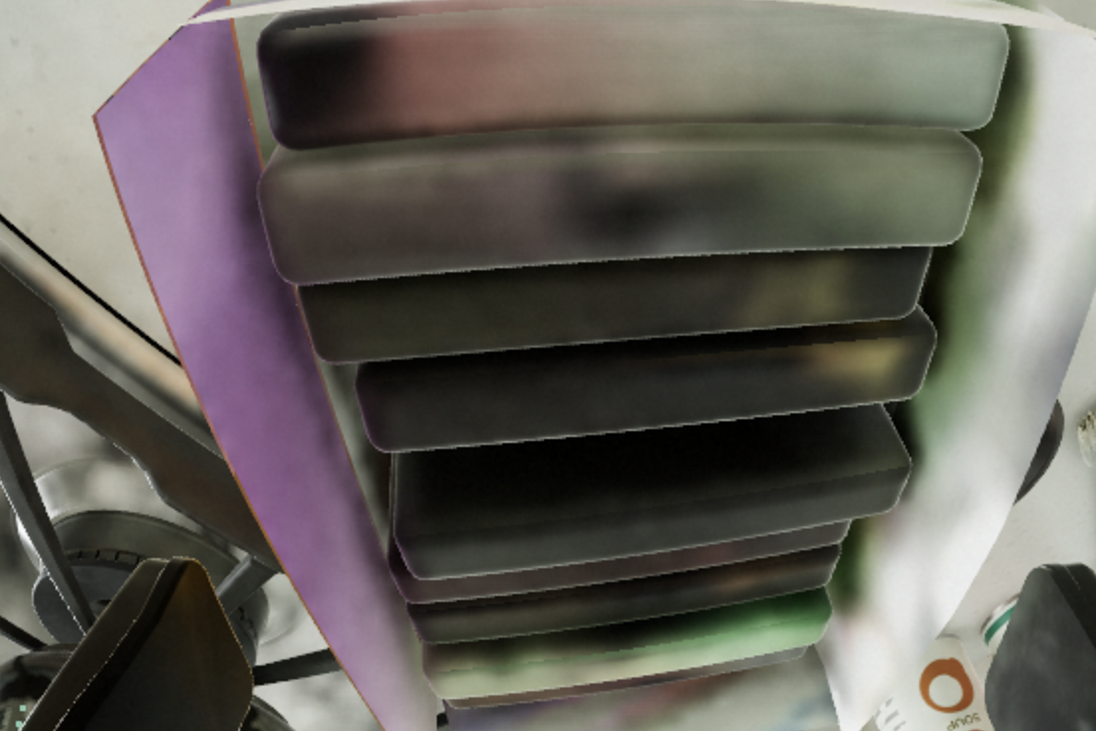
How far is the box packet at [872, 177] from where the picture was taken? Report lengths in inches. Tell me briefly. The distance between the lens and the box packet at [872, 177] is 2.9 inches.
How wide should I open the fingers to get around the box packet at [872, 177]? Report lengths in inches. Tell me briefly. In reality, the box packet at [872, 177] is 0.5 inches wide.
